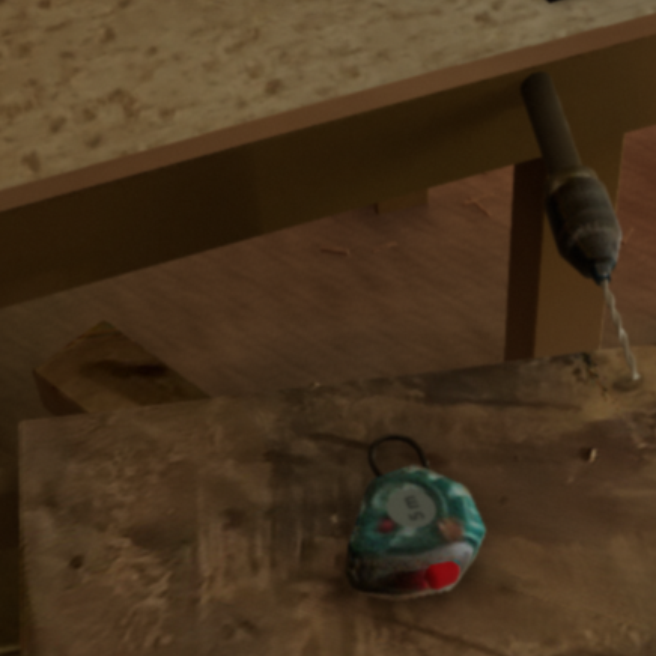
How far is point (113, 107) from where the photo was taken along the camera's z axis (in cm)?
117.6

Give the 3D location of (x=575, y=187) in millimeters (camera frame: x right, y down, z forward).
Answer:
(167, -95, 1119)

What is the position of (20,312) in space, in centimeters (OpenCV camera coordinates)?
(-37.4, -1.9, 199.2)

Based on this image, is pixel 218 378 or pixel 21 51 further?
pixel 218 378

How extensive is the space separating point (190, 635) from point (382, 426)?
0.205 meters

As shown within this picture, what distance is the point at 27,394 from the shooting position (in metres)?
1.896

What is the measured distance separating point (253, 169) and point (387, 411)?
0.731 ft

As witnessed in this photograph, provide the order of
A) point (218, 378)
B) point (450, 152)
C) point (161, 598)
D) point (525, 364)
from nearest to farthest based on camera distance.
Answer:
point (161, 598), point (525, 364), point (450, 152), point (218, 378)

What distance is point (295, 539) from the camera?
3.224ft

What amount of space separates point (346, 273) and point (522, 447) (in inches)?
38.56

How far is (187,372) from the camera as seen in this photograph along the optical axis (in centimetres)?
191.0

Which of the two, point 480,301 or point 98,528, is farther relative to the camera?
point 480,301

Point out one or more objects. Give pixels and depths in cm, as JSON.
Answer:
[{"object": "teal tape measure", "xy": [414, 527], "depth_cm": 94.9}]

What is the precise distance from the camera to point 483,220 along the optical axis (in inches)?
81.46

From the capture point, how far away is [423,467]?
100.1cm

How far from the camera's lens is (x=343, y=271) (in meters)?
2.016

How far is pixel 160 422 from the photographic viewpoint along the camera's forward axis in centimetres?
104.5

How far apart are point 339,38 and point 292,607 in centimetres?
45.2
